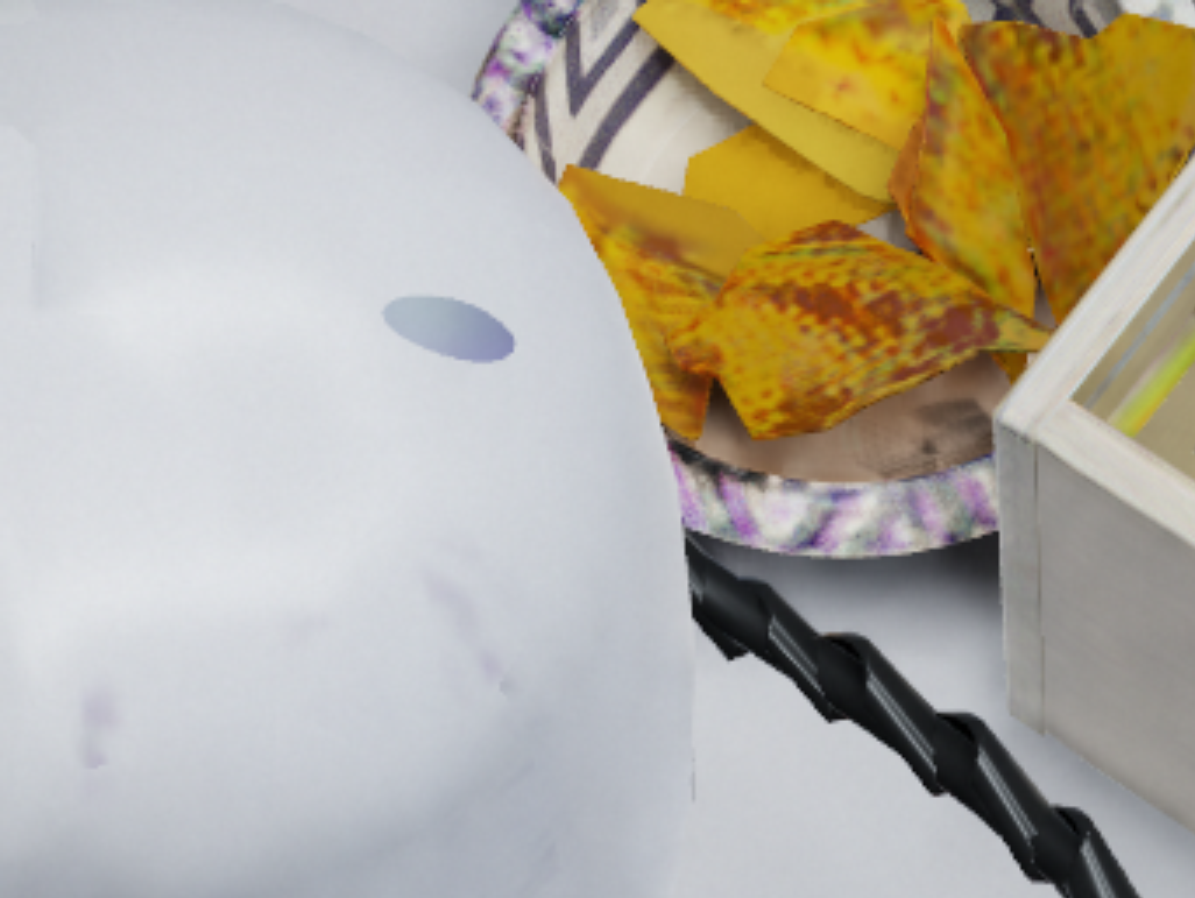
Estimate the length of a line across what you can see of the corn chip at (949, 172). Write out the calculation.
Actual size ≈ 1.9 cm
Opposite edges: (915, 180), (1009, 160)
Size in the image = √((1009 − 915)² + (180 − 160)²) = 96 px
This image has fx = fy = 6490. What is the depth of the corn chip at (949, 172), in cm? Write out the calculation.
Distance = focal length × actual size / size in the image = 6490 × 1.9 / 96 = 128.4 cm
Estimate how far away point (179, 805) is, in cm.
55.7
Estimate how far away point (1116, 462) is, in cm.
109.9
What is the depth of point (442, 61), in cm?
128.4
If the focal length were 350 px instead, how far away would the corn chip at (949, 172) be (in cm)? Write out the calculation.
Distance = focal length × actual size / size in the image = 350 × 1.9 / 96 = 6.9 cm
